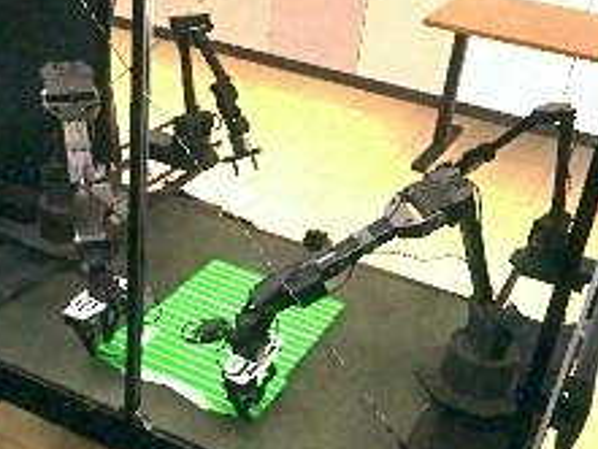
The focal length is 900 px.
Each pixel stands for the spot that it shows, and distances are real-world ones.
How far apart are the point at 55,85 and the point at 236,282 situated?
0.564m

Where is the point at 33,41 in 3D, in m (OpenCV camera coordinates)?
(-0.576, -0.395, 1.957)

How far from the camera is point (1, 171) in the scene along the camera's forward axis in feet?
6.671

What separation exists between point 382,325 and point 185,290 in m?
0.416

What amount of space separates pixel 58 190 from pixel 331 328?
65.0 cm

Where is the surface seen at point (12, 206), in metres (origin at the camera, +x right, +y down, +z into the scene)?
(-0.634, -0.039, 1.959)

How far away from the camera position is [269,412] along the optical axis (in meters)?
1.563

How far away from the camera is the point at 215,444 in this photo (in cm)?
147.2

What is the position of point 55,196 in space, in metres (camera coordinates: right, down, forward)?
(-0.521, -0.060, 1.903)

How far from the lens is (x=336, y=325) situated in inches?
72.01

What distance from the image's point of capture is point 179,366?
1640 mm

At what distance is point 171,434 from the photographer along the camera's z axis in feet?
4.775

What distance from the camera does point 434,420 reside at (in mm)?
1580

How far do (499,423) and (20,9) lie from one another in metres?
1.265

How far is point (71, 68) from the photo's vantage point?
1.685 m

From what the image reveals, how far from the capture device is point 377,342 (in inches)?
70.67
